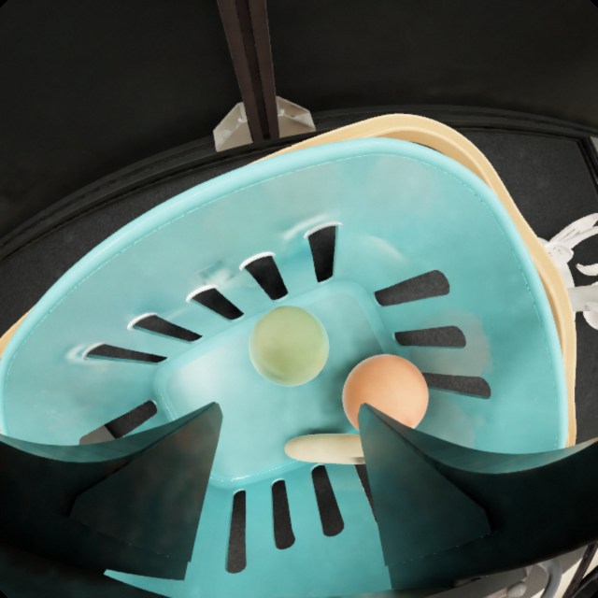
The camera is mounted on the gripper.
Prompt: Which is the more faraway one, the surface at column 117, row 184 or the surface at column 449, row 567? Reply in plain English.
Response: The surface at column 117, row 184, by depth.

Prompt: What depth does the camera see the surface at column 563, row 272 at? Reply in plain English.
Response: That's 19.9 cm.

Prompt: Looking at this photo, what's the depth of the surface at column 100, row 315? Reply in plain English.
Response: Somewhere near 10.0 cm.

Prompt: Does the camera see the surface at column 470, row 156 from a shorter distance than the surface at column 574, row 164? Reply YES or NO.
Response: YES

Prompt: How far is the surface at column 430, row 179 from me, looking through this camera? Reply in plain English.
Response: That's 8.7 cm.

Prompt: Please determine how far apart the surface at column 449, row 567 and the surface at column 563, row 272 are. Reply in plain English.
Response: Somewhere around 29.4 cm.

